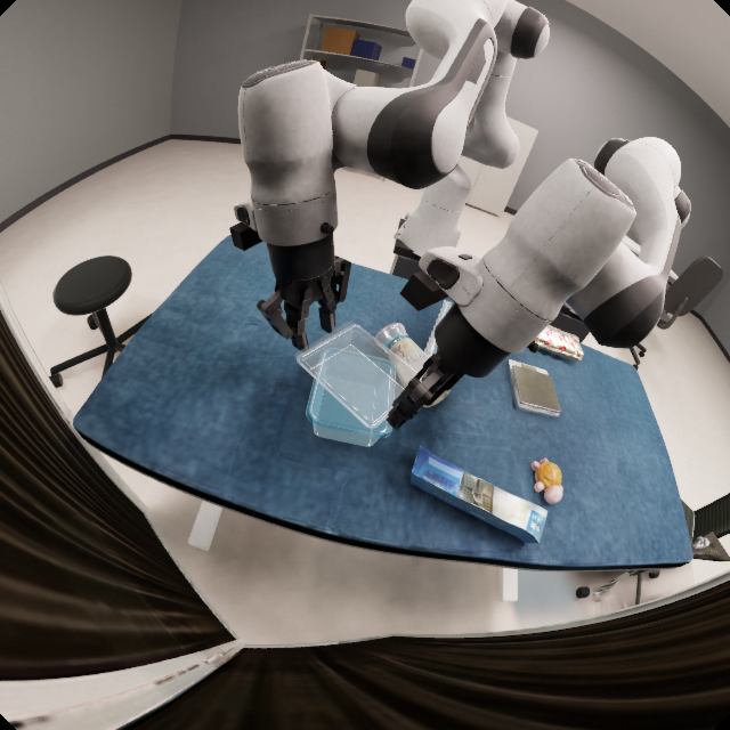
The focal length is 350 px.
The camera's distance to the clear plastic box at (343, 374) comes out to 43.6 cm.
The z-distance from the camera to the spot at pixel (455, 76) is 23.7 cm.
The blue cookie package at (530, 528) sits 38.8 cm from the camera.
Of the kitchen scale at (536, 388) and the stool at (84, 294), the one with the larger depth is the stool.
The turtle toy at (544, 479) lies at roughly 48.1 cm from the camera.
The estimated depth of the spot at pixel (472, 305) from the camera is 28.9 cm.
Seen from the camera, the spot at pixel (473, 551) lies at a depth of 40.2 cm.
